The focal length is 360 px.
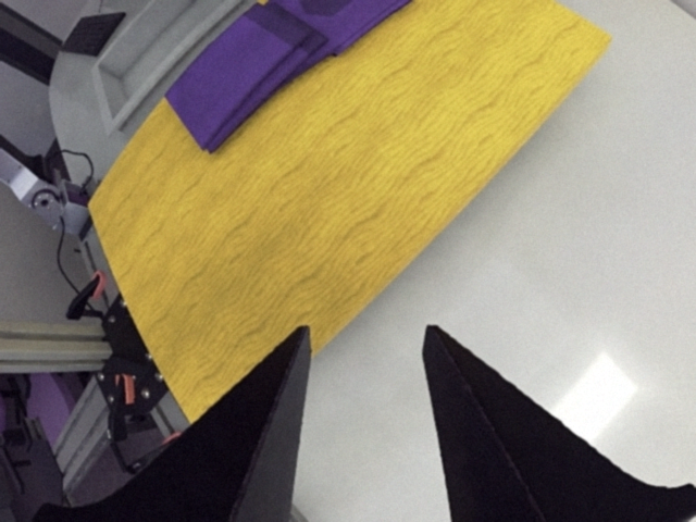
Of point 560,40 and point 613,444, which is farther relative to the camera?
point 613,444

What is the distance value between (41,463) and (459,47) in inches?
39.02

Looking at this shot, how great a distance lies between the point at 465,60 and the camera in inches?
10.26

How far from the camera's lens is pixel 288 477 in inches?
2.82

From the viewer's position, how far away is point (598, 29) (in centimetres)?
22.3

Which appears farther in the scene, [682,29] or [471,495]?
[682,29]

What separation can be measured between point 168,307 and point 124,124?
1.202 feet

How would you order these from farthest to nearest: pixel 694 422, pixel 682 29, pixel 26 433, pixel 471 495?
1. pixel 26 433
2. pixel 682 29
3. pixel 694 422
4. pixel 471 495

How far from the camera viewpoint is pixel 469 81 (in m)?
0.257

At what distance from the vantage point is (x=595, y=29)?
224 mm

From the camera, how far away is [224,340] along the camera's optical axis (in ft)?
0.957

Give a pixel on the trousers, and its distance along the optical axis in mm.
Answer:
(255, 54), 315 mm

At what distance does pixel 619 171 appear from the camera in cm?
29.4

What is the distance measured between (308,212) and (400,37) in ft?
0.604

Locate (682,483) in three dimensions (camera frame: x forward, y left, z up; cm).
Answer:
(21.2, -35.7, -23.7)

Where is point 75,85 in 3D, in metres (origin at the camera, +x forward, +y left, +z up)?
(0.727, 0.766, 0.494)

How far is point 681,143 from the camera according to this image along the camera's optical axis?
10.56 inches

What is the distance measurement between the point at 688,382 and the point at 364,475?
1.172 feet
